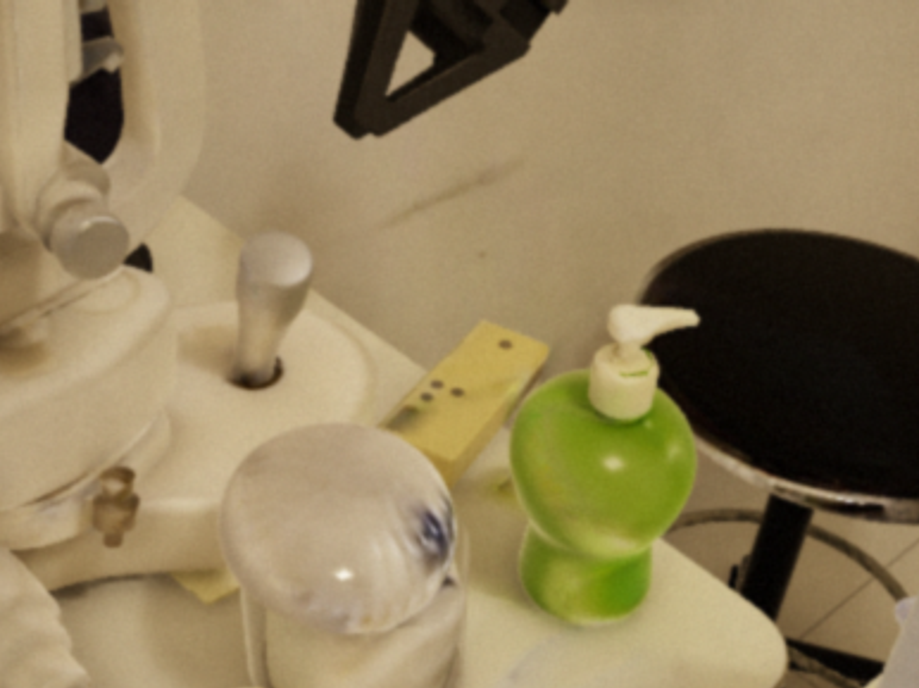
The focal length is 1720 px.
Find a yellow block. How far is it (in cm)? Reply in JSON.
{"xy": [439, 432], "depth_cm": 82.2}
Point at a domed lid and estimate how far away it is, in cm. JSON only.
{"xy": [298, 498], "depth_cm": 64.7}
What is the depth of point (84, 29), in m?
0.958
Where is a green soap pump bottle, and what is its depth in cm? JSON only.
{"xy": [586, 553], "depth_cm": 73.7}
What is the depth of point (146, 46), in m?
0.639
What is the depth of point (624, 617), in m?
0.782
